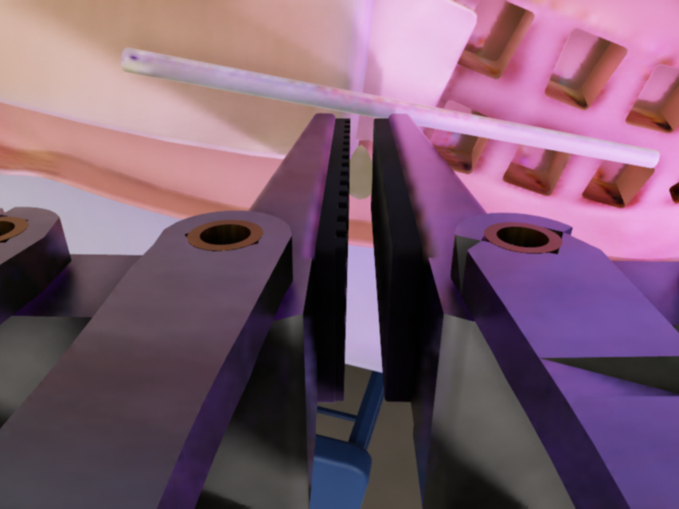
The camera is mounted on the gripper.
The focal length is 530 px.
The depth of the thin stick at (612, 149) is 12 cm.
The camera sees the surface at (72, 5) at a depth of 12 cm.
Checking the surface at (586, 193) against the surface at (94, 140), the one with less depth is the surface at (586, 193).
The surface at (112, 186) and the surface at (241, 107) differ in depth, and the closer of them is the surface at (241, 107).
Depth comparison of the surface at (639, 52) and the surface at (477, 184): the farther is the surface at (477, 184).
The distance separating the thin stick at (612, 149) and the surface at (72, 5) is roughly 13 cm.
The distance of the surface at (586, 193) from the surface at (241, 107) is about 9 cm.
